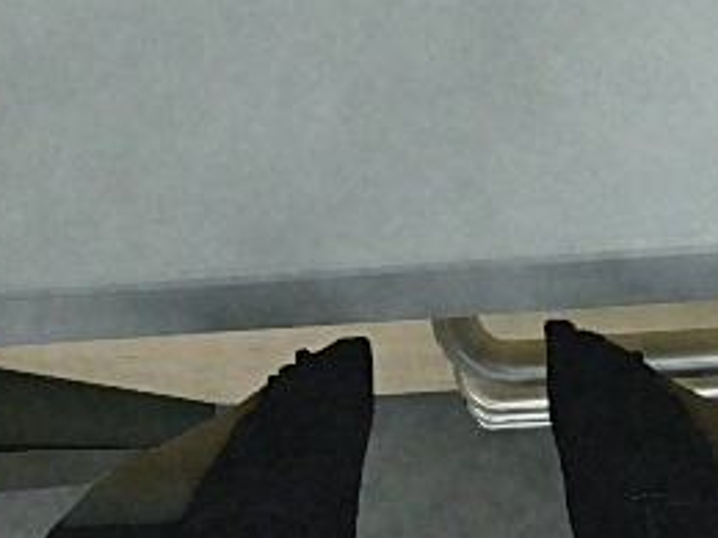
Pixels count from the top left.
How far from the camera would you say the spot at pixel x=683, y=451 is (inches)?
4.2 in.
How far from the camera would you say the spot at pixel x=584, y=255 is (inches)?
3.3 in.
How far from the camera would you say the spot at pixel x=280, y=390 is (inches)?
5.7 in.
How far from the camera would you say the spot at pixel x=1, y=78 is (inches)?
3.6 in.
